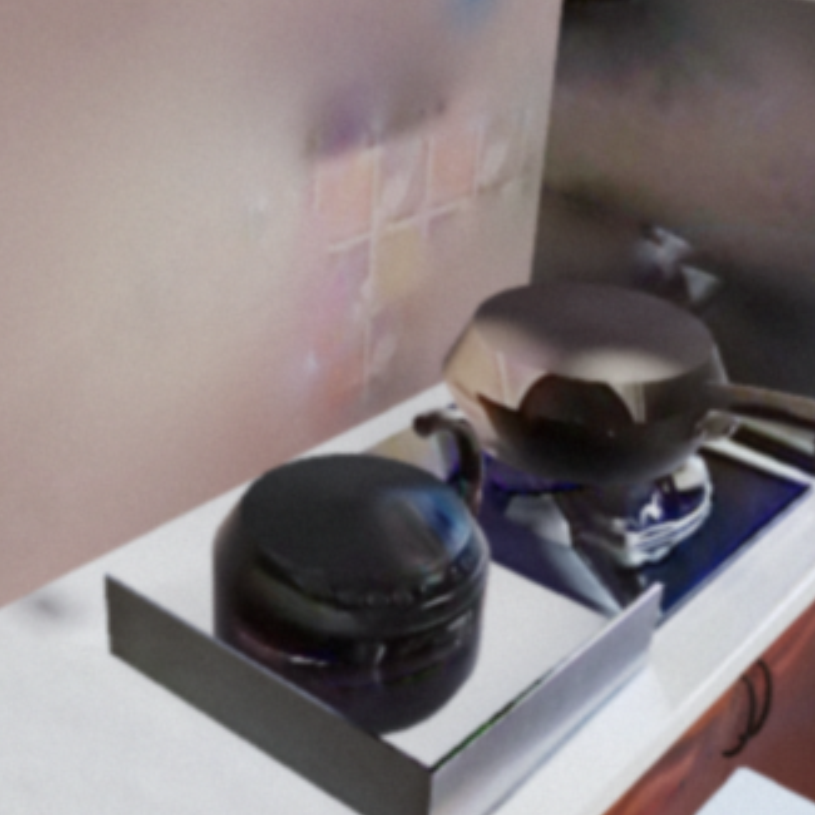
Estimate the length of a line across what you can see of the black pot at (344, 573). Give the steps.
Physical size ≈ 23.9 cm
Edge pixels: (213, 578), (488, 569)
Size in the image = √((488 - 213)² + (578 - 569)²) = 275 px
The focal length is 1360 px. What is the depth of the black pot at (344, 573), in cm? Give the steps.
Depth = focal length · physical size / size in the image = 1360 · 23.9 / 275 = 118.2 cm
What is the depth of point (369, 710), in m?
1.164
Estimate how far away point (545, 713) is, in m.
1.166
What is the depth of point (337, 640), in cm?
112.2
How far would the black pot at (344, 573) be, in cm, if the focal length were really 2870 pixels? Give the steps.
Depth = focal length · physical size / size in the image = 2870 · 23.9 / 275 = 249.4 cm
